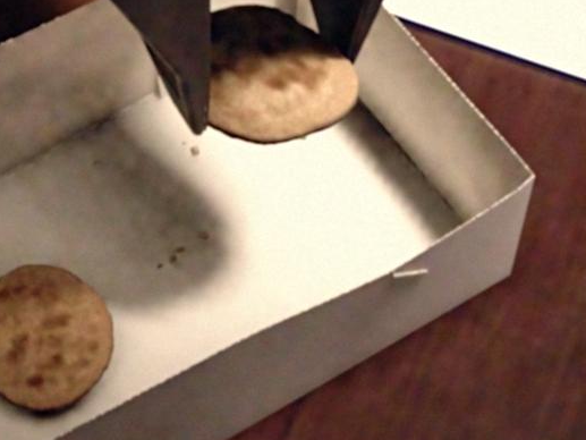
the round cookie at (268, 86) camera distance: 35cm
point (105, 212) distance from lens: 42cm
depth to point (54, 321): 39cm
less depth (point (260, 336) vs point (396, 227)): point (260, 336)
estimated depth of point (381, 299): 37cm
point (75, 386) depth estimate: 38cm
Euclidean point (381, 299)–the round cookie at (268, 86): 6cm
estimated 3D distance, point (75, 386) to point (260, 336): 6cm
